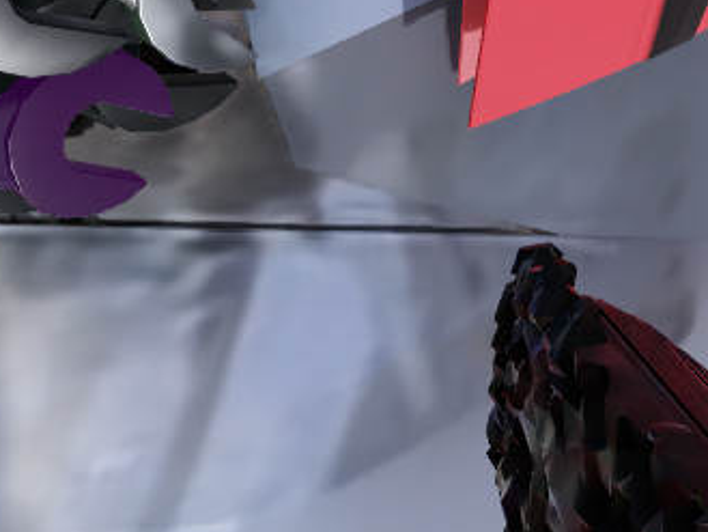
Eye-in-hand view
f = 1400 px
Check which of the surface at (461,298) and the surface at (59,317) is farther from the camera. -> the surface at (461,298)
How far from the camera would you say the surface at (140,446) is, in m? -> Around 0.221 m.
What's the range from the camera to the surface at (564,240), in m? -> I'd estimate 0.269 m.
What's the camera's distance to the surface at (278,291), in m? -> I'd say 0.226 m.
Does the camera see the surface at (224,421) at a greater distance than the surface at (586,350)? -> yes
